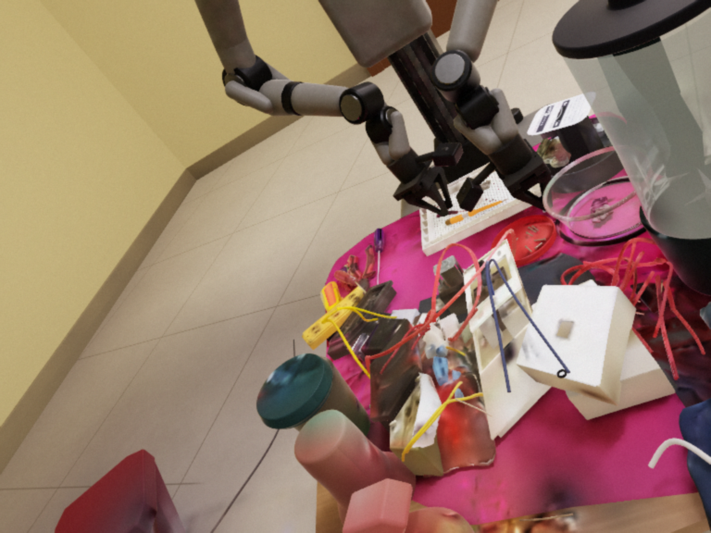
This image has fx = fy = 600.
- distance from the cream box located at column 641, row 376 to pixel column 106, row 521? (in cm) Number only.
= 114.1
- How far back from the lens is the cream box located at column 641, row 376? (in cm) Number only.
= 60.9
- Which is more close to camera, pixel column 431, row 153 or pixel column 106, row 521?
= pixel column 431, row 153
- What's the distance to pixel column 510, row 336 from the camera position? (in cm) Number only.
= 79.2
- does pixel column 446, row 126 sit closer to the lens than pixel column 290, row 101 does
= Nope
- Quick one: depth of pixel column 631, row 312? (in cm) Number only.
= 66.5
- Give me the range from the camera to pixel column 494, row 125. (in cm) Number only.
= 91.0
